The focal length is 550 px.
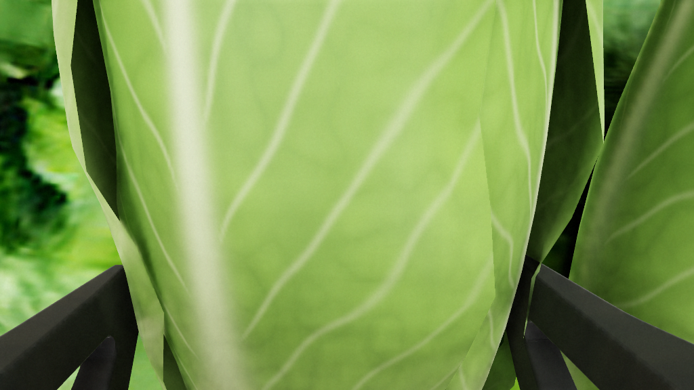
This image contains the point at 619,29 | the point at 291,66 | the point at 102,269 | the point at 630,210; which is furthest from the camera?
the point at 619,29

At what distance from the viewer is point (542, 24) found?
7.4 cm

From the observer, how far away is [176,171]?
69mm

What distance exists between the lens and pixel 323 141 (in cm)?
6.3

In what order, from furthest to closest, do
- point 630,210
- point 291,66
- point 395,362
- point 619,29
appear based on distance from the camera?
1. point 619,29
2. point 630,210
3. point 395,362
4. point 291,66

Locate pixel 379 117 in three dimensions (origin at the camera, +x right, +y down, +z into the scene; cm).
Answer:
(0.4, -0.9, 6.2)

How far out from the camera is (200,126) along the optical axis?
2.53 inches

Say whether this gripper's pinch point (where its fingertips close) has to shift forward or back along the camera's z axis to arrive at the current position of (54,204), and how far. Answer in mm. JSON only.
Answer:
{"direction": "forward", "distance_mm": 29}

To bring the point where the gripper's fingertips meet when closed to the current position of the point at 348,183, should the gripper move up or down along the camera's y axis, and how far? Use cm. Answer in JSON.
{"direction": "up", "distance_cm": 2.0}

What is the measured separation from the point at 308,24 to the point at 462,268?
38mm

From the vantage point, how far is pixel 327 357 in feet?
0.263

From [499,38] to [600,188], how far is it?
0.201 ft

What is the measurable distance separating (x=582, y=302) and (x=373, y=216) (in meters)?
0.043

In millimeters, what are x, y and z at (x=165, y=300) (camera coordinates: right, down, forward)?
(-29, 17, 86)

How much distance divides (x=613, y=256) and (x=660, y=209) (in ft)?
0.052

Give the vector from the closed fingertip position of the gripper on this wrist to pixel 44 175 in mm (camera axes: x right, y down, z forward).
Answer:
(-77, -24, 30)

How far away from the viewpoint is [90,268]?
0.149 m

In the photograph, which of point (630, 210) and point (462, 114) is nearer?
point (462, 114)

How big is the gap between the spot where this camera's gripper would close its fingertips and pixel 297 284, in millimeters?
46

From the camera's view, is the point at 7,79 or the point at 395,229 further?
the point at 7,79

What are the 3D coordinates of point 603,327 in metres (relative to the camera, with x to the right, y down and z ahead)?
(0.037, 0.019, 0.080)

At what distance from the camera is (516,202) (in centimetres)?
8.3

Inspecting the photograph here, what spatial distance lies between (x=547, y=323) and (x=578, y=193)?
0.078 feet

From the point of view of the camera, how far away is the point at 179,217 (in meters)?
0.073

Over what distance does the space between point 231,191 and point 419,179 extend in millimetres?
23

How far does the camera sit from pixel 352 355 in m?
0.080
